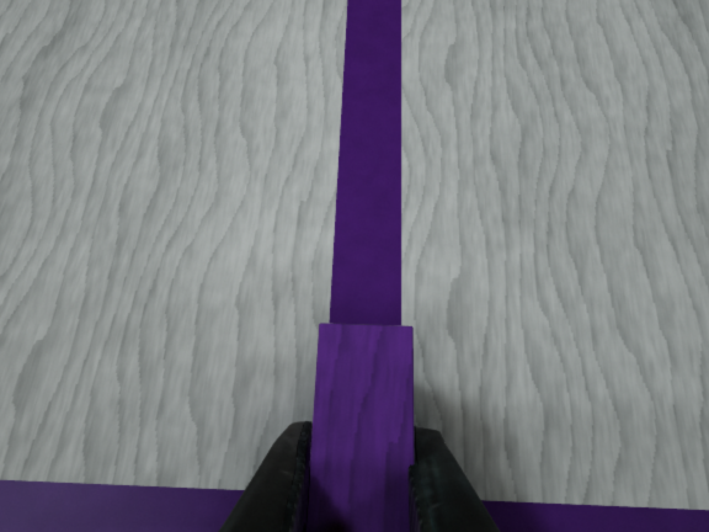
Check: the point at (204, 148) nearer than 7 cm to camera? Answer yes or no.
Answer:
No
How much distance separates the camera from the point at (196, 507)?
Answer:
Approximately 10.4 cm
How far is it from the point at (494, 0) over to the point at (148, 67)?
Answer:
Approximately 9.0 cm
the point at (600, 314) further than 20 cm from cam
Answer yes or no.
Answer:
No
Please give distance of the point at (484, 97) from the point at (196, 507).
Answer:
Approximately 10.7 cm
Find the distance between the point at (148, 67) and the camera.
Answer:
Approximately 14.9 cm
